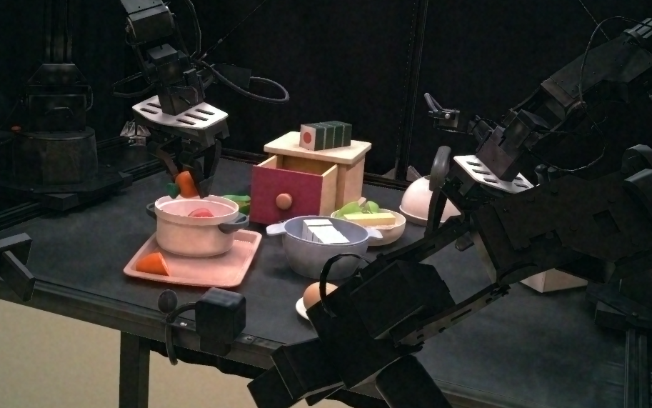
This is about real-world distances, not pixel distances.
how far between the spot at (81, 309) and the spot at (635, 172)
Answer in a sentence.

The segment joining the spot at (81, 309) and the spot at (635, 172) has a length of 0.71 m.

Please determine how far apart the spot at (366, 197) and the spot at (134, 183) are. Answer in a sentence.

A string stretched from the spot at (366, 197) to the spot at (134, 183) would measure 0.42 m.

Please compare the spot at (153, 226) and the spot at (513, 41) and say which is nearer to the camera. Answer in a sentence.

Of the spot at (153, 226) and the spot at (513, 41), nearest the camera position is the spot at (153, 226).

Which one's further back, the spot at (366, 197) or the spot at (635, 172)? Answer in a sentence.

Ranking the spot at (366, 197) and the spot at (635, 172) by depth, the farther comes out as the spot at (366, 197).

